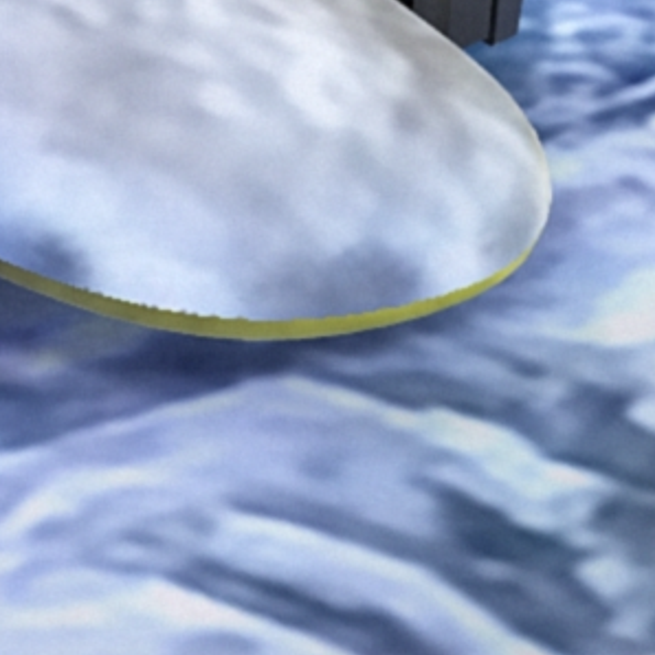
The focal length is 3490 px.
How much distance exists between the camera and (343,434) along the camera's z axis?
1.260 ft

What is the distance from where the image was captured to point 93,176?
0.390 m

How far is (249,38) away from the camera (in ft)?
1.351

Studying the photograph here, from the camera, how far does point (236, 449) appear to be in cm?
38.1

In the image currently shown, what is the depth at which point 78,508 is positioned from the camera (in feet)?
1.215

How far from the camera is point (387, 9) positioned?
42.4 cm

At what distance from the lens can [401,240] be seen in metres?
0.388

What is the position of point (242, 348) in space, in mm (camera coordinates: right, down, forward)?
(-10, 2, 397)

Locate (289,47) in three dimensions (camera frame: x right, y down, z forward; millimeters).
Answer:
(-5, -33, 411)

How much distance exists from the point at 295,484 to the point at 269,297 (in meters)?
0.021

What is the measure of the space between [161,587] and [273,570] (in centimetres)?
1.2

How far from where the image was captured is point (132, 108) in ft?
1.307

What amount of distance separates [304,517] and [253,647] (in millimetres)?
23

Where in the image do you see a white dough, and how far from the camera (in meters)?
(275, 137), 0.396 meters

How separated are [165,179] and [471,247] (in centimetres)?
3.5
